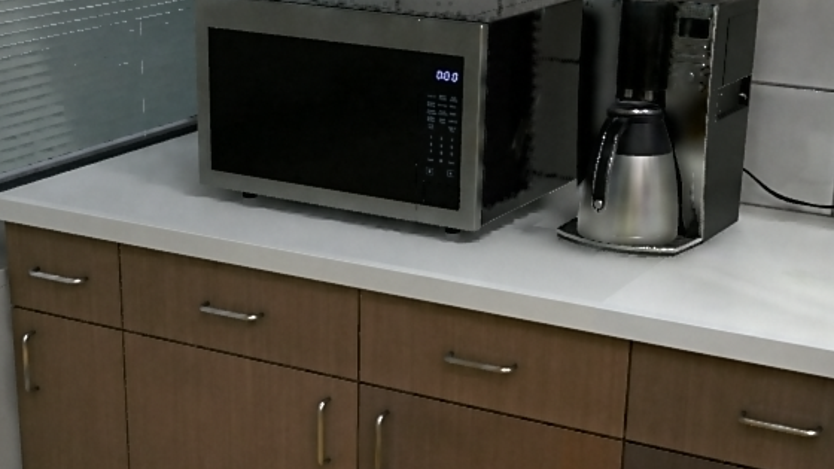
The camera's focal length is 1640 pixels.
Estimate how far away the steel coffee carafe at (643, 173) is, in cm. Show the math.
Actual size ~ 13.3 cm
Opposite edges: (585, 173), (676, 173)
Size in pixels = 676 - 585 = 91 px
Distance from the camera = focal length * actual size / size in pixels = 1640 * 13.3 / 91 = 239.7 cm
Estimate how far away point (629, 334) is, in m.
2.187
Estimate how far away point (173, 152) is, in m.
2.988
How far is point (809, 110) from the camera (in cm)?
260.7
